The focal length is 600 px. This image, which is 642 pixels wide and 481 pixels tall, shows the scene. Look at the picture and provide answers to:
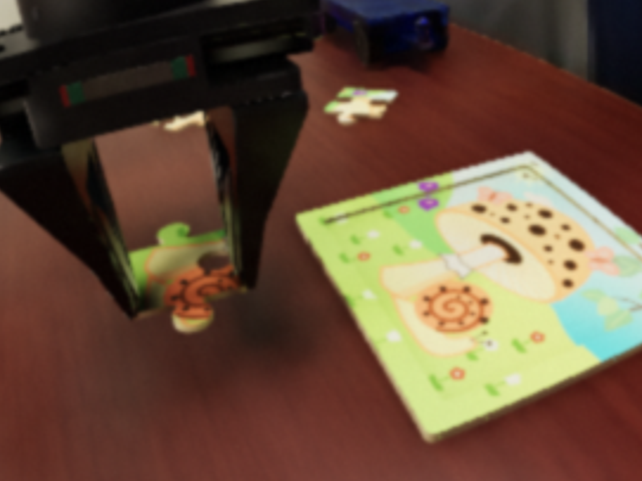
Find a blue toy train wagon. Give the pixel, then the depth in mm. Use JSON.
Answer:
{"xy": [387, 10], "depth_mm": 465}

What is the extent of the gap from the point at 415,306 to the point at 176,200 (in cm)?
16.0

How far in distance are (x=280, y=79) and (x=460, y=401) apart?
0.12m

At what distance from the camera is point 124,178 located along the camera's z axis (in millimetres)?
365

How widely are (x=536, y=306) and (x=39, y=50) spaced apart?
7.93 inches

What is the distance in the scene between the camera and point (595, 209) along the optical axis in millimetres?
282

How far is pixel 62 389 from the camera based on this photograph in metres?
0.22

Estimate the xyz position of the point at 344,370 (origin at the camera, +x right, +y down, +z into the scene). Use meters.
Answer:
(0.009, 0.048, 0.222)

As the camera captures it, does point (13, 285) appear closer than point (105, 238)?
No

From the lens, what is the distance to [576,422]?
7.52 inches

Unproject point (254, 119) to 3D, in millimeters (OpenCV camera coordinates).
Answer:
(-17, -31, 153)

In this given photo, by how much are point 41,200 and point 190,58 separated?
0.06 meters

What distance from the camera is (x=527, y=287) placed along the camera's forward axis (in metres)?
0.24

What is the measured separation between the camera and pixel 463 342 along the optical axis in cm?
22.4

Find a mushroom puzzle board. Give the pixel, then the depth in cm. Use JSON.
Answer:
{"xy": [553, 309], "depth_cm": 23.3}

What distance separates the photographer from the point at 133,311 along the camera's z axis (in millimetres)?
196

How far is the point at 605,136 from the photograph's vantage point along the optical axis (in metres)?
0.35

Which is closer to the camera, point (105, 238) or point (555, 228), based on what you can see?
point (105, 238)
